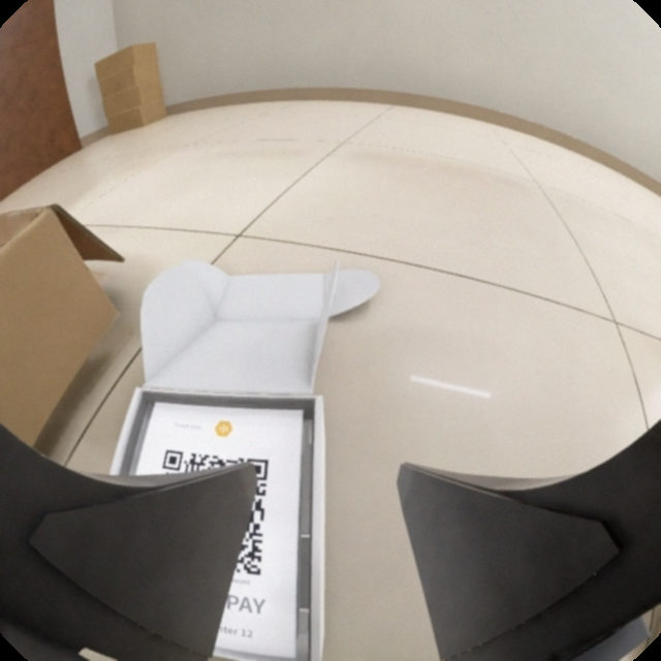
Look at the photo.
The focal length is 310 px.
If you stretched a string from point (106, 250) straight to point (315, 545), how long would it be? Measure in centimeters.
37.0 centimeters
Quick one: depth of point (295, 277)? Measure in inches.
14.6 inches
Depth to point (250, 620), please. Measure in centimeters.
10.1 centimeters
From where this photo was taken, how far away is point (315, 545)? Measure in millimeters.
122 millimeters
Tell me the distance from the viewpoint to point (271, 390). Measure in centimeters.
18.0 centimeters
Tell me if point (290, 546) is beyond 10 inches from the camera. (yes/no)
no
